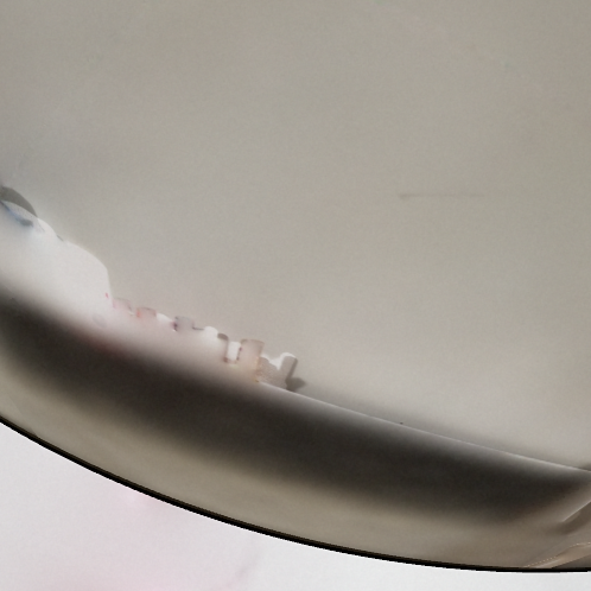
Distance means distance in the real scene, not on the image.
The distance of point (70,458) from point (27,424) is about 16.6 centimeters.
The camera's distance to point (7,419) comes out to 92.8 centimeters.
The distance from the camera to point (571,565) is 91.4 centimeters.
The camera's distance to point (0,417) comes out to 93.0 centimeters.
